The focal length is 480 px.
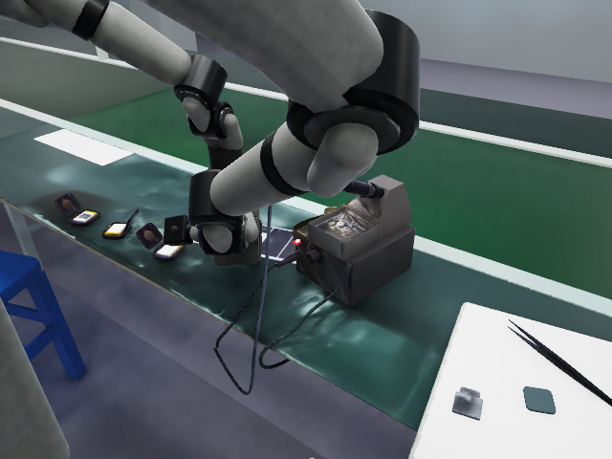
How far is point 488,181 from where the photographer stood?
101.8 centimetres

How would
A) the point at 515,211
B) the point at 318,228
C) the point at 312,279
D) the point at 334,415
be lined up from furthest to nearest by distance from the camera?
1. the point at 334,415
2. the point at 515,211
3. the point at 312,279
4. the point at 318,228

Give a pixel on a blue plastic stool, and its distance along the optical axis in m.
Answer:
(28, 268), 1.301 m

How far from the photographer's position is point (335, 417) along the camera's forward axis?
1413 mm

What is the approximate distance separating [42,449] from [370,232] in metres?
0.446

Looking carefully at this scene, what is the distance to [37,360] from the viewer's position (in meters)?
1.619

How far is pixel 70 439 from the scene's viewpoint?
4.485 ft

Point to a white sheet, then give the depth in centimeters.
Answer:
(82, 143), 122.0 centimeters

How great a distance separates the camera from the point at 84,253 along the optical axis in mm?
2151

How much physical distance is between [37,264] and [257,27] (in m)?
1.316

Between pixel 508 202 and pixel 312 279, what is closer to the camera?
pixel 312 279

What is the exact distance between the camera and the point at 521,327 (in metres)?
0.627

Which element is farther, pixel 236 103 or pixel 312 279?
pixel 236 103

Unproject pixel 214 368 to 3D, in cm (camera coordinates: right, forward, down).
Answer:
(-29.8, 157.8, 45.4)

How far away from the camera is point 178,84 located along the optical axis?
26.50 inches

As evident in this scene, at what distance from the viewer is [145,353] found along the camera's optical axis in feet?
5.380

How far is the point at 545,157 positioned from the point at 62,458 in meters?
1.099

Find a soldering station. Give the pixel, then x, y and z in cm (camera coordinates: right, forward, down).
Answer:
[329,268], at (3.3, 68.3, 5.5)

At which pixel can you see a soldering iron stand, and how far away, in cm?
(335,231), 67.5 cm

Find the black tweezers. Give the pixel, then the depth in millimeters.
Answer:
[559, 362], 565 millimeters

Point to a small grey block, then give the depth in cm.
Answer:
(465, 404), 52.5 cm

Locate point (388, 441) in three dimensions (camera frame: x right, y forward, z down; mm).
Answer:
(230, 1345, 589)

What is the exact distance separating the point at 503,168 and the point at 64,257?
1853 mm
